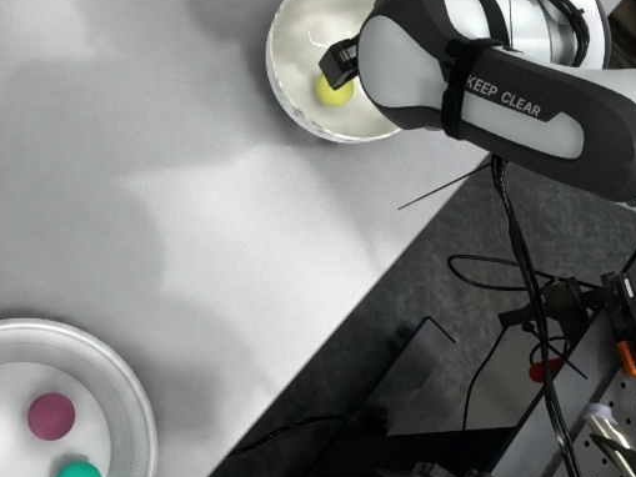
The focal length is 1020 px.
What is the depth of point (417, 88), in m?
0.663
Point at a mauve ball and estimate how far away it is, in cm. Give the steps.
Position in the image: (53, 415)
Opposite edges: (40, 438), (62, 394)
Size in pixels = √((62 − 40)² + (438 − 394)²) = 49 px
Real size ≈ 3.9 cm
Distance from the camera = focal length × real size ÷ size in pixels = 1020 × 3.9 ÷ 49 = 81.2 cm
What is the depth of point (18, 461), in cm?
86.5
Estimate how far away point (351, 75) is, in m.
0.947
